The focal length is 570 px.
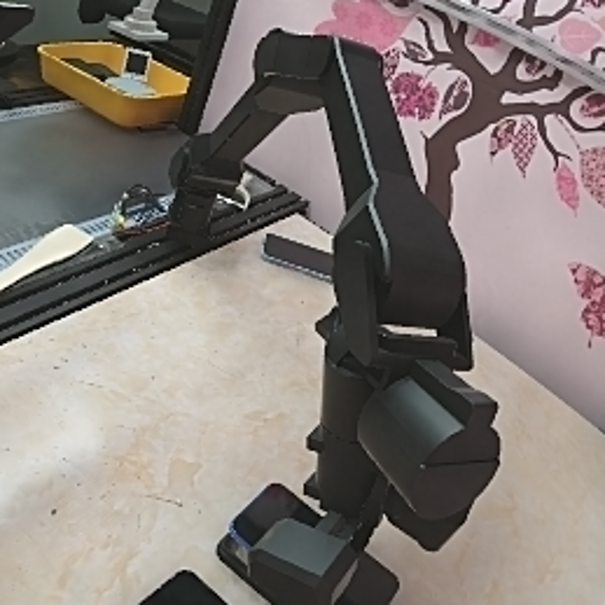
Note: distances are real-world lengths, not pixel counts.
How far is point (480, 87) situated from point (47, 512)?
81.5 centimetres

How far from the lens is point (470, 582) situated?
1.696 ft

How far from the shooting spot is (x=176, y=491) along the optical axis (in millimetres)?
472

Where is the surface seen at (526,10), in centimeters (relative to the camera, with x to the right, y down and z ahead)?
(36.1, -41.9, 73.9)

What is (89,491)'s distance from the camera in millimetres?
434

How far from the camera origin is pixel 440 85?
2.803 feet

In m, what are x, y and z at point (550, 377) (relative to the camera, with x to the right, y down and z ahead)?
(0.435, 0.130, 0.927)

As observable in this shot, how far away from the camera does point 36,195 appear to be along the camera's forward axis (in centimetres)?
73.0

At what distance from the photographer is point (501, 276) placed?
92.0cm

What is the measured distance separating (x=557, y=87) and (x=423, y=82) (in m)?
0.22

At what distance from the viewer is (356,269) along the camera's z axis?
314mm

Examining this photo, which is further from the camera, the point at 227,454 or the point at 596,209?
the point at 596,209

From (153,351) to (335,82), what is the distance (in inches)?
13.66

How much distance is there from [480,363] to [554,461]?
0.622 ft

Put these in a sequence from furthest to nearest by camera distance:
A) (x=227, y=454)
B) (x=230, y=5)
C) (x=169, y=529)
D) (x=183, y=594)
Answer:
(x=230, y=5) > (x=227, y=454) > (x=169, y=529) > (x=183, y=594)

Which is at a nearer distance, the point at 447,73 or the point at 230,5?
the point at 447,73

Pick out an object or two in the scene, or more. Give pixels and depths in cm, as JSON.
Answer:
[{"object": "pale wooden spatula", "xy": [66, 244], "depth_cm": 66.1}]

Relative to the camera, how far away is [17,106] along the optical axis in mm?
934
